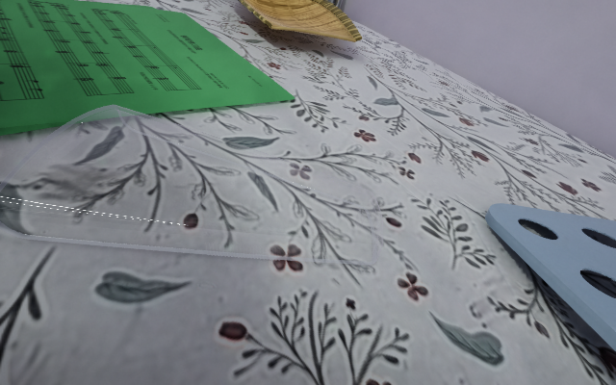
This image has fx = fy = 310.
What's farther from the viewpoint: the surface at x=176, y=110 or the green music sheet at x=22, y=128?
1) the surface at x=176, y=110
2) the green music sheet at x=22, y=128
Answer:
1)
How far off is the surface at x=388, y=61 from whoever took this picture?
1) 66 centimetres
2) 101 centimetres
3) 154 centimetres
4) 43 centimetres
Answer:
4)
The green music sheet at x=22, y=128 is how far from the surface at x=255, y=81?
1) 15 centimetres
2) 69 centimetres
3) 7 centimetres
4) 32 centimetres
Answer:
1)
From the camera's point of view, is the light blue perforated panel at x=559, y=255 more than 8 centimetres away?
1) Yes
2) No
Answer:
1)
Range to the surface at x=551, y=316?
1) 14 centimetres
2) 20 centimetres
Answer:
1)
Depth comparison between the surface at x=529, y=346 and the surface at x=255, y=81: which is farther?
1) the surface at x=255, y=81
2) the surface at x=529, y=346
Answer:
1)
